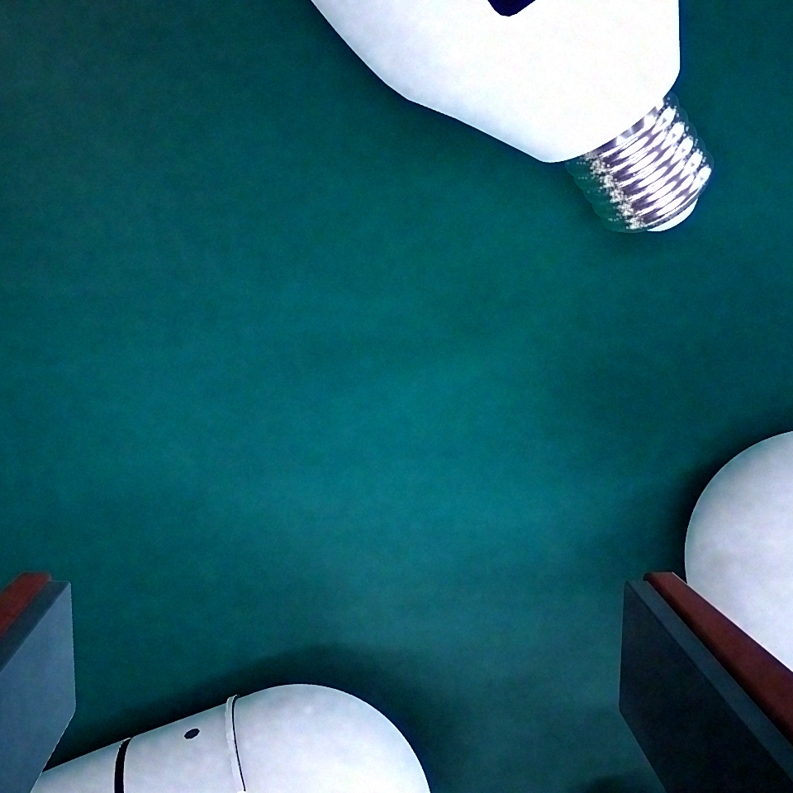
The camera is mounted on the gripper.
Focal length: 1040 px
Should the hand be moved left or right to match up with point (x=144, y=412)?
A) left B) right
Answer: A
whats the distance to point (x=412, y=349) from the gripper fingers
A) 0.102 meters B) 0.065 meters C) 0.254 meters D) 0.161 meters
Answer: A
From the tips of the fingers, how far forward along the approach axis is point (x=144, y=412)?
A) 0.029 meters B) 0.150 meters C) 0.087 meters D) 0.051 meters
Answer: C
